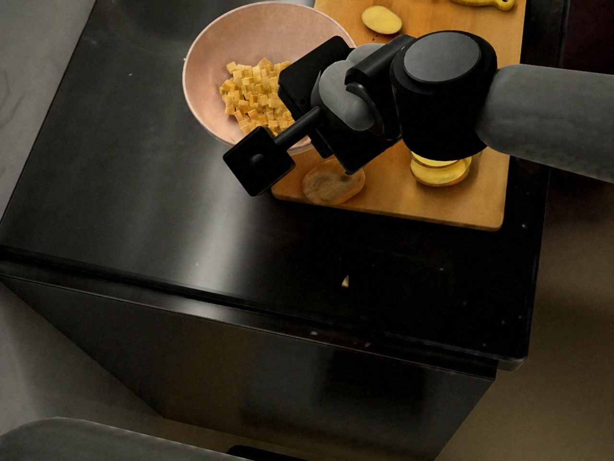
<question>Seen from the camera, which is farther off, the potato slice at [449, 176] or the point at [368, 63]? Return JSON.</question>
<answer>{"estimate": "potato slice at [449, 176]"}</answer>
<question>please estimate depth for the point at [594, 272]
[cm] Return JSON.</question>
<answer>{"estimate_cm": 164.0}</answer>
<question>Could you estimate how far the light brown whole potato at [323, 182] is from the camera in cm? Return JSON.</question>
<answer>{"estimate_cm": 76.8}</answer>
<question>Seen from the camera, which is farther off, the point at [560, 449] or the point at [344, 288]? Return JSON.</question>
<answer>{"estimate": "point at [560, 449]"}</answer>
